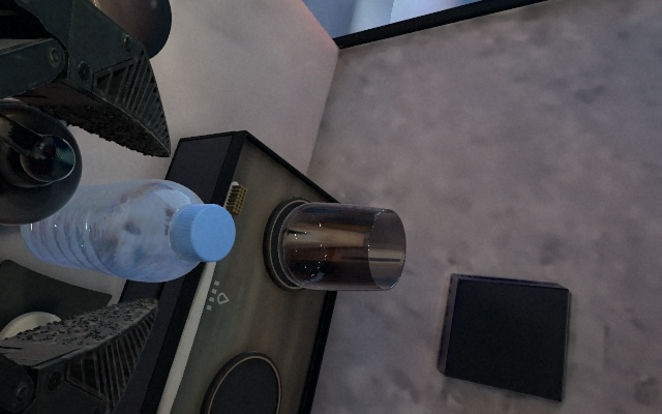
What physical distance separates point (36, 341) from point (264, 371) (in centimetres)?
28.0

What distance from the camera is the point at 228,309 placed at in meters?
0.366

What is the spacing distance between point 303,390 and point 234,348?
0.111 meters

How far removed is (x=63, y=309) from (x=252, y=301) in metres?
0.140

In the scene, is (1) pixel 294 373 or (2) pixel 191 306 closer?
(2) pixel 191 306

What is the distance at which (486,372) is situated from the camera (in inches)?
14.45

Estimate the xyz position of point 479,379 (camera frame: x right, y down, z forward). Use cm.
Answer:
(11.9, 13.8, 36.8)

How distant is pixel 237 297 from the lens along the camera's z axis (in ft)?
1.229

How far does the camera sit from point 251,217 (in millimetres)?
388

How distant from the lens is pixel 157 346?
0.327 metres

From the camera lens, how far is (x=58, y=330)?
5.75 inches

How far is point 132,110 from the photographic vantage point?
0.148m

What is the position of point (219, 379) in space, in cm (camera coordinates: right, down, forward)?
(-8.5, 13.2, 35.1)

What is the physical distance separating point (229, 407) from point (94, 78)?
0.305 meters

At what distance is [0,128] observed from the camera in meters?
0.207

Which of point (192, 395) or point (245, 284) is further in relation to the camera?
point (245, 284)

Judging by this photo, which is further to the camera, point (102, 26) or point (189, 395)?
point (189, 395)
